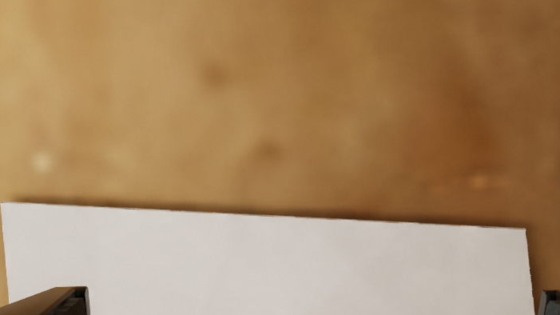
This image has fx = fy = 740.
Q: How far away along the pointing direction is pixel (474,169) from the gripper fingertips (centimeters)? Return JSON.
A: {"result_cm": 7.2}
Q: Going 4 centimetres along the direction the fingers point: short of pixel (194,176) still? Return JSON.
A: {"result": true}
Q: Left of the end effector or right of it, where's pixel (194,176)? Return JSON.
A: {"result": "left"}
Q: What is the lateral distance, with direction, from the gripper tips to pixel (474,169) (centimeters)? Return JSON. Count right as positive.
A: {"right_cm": 4.2}
